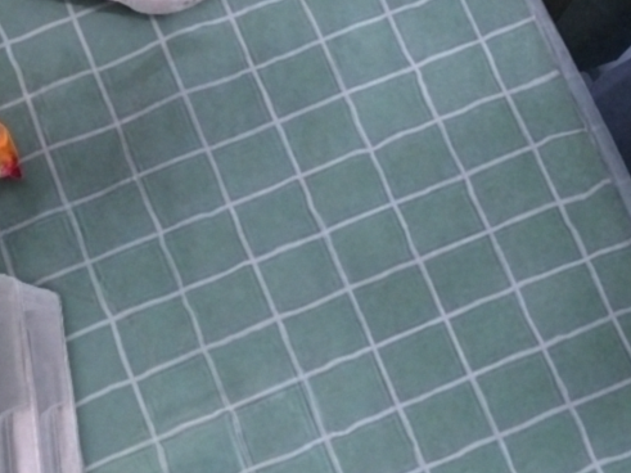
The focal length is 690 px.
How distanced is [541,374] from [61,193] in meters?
0.32

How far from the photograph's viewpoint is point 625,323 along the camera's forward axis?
16.65 inches

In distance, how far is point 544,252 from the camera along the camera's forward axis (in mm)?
431

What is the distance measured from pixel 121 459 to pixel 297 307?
14.0cm

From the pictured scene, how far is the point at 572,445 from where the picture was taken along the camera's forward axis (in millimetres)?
408

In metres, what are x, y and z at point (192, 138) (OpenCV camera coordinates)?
(-0.078, -0.061, 0.440)

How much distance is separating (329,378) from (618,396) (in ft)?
0.57

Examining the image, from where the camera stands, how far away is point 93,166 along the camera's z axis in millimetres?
438

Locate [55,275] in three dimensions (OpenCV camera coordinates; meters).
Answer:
(-0.161, 0.025, 0.422)

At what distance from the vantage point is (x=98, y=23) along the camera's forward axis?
1.503 ft

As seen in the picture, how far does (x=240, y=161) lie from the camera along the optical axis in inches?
17.36

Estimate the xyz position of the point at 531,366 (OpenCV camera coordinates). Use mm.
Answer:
(131, 80, 417)

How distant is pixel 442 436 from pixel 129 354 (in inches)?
7.74

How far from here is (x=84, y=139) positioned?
442mm

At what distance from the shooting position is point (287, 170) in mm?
441

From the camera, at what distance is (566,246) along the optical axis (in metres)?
0.43
